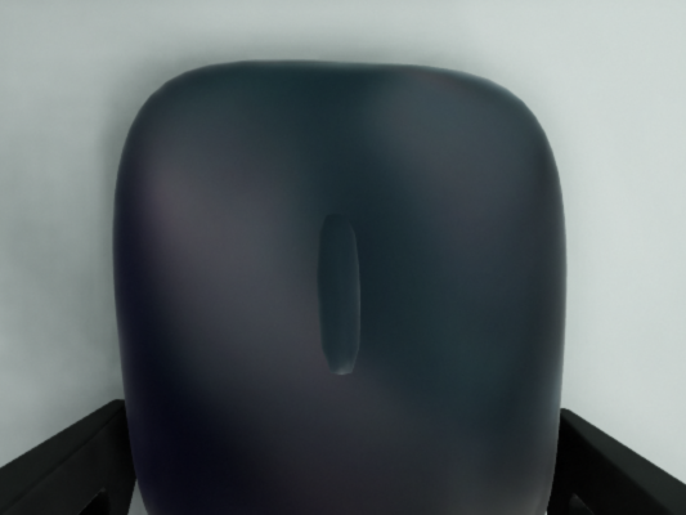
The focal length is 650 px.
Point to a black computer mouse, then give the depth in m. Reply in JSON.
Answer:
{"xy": [431, 281], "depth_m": 0.080}

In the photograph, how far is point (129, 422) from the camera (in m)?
0.102

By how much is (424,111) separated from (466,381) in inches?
1.37

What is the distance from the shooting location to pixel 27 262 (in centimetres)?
11.2

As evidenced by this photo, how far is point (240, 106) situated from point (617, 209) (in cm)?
6.6

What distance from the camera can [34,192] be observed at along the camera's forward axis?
0.107 meters

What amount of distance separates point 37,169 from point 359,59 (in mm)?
54

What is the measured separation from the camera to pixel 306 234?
3.10 inches

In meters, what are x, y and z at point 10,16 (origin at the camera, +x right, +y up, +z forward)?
(-0.049, 0.036, 0.098)

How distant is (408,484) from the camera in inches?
3.40

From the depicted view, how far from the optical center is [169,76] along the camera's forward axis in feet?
0.330

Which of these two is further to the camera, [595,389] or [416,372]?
[595,389]

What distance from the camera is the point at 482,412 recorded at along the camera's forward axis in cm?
8.5

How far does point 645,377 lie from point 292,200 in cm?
8.1

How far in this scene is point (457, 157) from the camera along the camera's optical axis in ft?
0.259

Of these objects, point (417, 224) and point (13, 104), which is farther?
point (13, 104)

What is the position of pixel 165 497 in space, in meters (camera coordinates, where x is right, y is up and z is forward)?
(-0.026, -0.036, 0.098)
